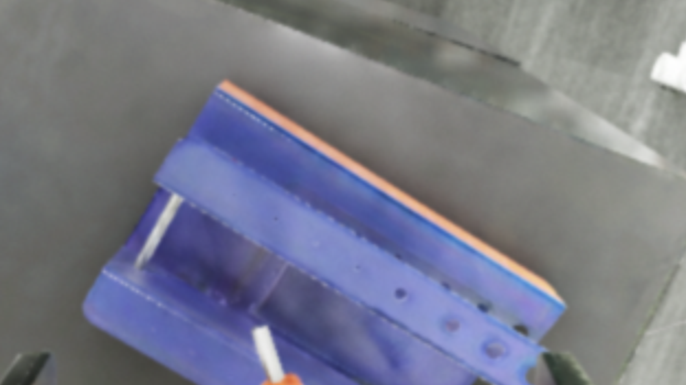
The spot at (x=588, y=23) lies at roughly 1408 millimeters from the camera.
The Euclidean distance from the spot at (x=539, y=238) to the spot at (x=588, y=23) measures 1007 millimeters.
Along the camera's viewing axis, the spot at (x=539, y=238) is 475 millimeters out.
Depth-wise, of the spot at (x=555, y=137) and the spot at (x=550, y=377), the nearer is the spot at (x=550, y=377).
The distance between the lens and the spot at (x=548, y=166) is 466 millimeters.
The actual distance between the spot at (x=550, y=377) and the spot at (x=566, y=234) is close to 323 millimeters.
distance from the spot at (x=555, y=137) to the spot at (x=548, y=166) is roughly 14 millimeters
